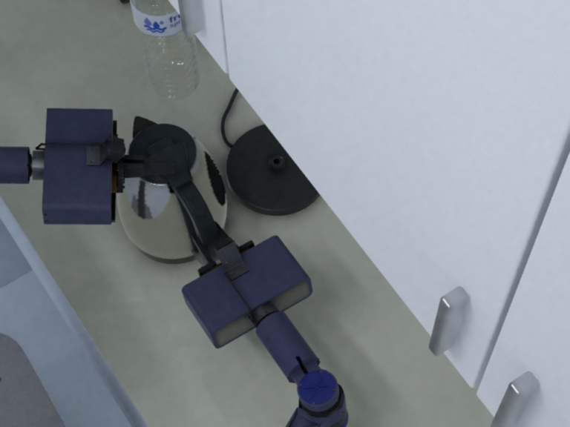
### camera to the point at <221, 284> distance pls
1.56 meters

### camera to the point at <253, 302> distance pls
1.54 meters

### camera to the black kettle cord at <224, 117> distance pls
1.89 meters

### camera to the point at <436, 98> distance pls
0.75 meters

